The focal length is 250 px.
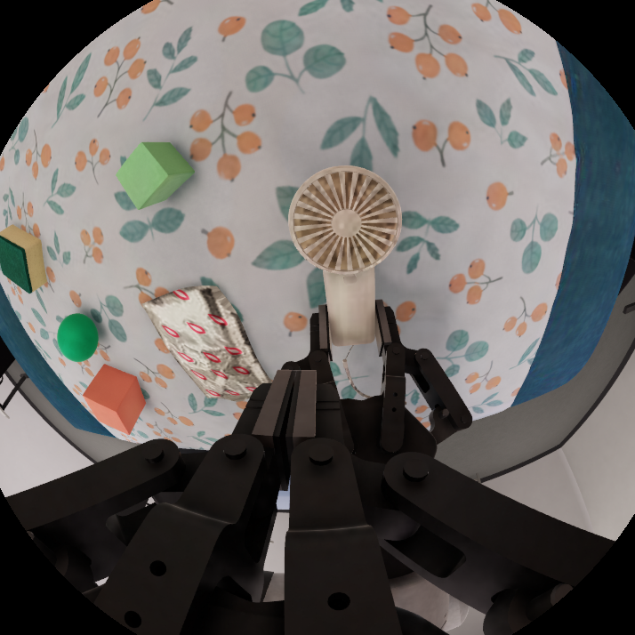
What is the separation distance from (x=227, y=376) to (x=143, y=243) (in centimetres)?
16.8

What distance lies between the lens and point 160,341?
25.6 centimetres

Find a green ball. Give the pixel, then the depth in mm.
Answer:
(79, 341), 203 mm

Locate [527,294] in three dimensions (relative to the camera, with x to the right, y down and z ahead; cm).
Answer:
(23.2, -2.6, 20.9)

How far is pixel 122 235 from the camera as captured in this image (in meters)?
0.183

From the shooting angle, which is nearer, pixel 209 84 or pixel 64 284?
pixel 209 84

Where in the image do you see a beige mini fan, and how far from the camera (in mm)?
(357, 235), 134 mm

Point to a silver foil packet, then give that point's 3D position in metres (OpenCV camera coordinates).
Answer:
[193,319], at (-0.123, 0.002, 0.229)

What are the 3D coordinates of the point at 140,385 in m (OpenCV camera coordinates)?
(-0.270, 0.102, 0.308)

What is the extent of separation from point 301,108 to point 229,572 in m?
0.215

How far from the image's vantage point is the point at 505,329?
0.236 meters

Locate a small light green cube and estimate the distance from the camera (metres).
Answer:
(147,164), 0.119 metres

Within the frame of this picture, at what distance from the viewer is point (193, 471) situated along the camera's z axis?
1.70 inches

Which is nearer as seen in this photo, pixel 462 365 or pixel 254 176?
pixel 254 176

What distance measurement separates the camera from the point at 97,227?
0.175 m

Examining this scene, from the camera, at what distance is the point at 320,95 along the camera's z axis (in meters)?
0.127

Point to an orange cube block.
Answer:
[121,405]

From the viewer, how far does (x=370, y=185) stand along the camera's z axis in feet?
0.387

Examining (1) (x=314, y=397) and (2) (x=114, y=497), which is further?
(1) (x=314, y=397)

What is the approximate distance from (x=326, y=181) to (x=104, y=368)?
395 millimetres

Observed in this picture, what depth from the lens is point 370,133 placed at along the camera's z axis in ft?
0.468

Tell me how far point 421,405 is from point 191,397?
321mm
